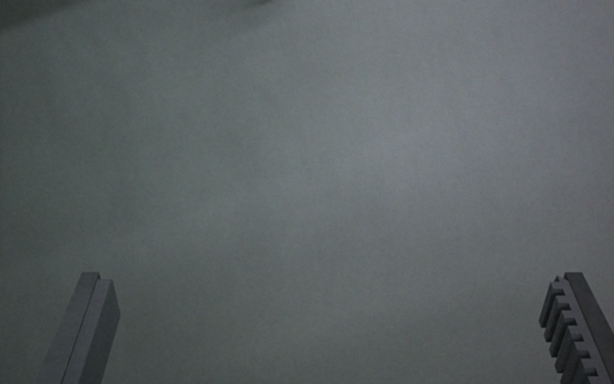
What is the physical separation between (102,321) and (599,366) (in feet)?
0.313

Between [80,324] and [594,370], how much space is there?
0.319 feet

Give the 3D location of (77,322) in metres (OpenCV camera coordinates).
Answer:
(-0.045, 0.025, 0.134)

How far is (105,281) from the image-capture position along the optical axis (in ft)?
0.471

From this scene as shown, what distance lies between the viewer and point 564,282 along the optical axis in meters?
0.143

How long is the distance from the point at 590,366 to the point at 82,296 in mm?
99

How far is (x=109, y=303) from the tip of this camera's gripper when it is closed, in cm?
4.7

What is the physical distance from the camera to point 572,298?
13.9cm

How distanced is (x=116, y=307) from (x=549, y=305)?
0.092m

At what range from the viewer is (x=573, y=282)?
143 millimetres

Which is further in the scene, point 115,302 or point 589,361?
point 115,302

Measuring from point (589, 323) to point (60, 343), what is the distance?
0.102 meters

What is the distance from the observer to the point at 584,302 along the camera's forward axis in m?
0.138

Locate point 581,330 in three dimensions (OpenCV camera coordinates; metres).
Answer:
(0.053, 0.027, 0.133)

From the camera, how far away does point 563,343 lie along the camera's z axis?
13.6 cm

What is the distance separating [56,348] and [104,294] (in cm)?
1.5

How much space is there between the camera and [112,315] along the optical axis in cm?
14.4

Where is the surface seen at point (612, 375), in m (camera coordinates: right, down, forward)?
(0.055, 0.033, 0.124)

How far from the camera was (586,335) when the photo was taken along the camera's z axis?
0.432 ft

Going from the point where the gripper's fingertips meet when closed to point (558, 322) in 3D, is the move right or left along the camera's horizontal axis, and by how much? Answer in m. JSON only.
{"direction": "right", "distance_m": 0.045}

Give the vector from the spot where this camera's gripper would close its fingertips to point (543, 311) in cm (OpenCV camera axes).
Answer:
(4.5, 0.3, -0.1)

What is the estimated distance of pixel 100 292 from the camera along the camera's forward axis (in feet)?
0.462
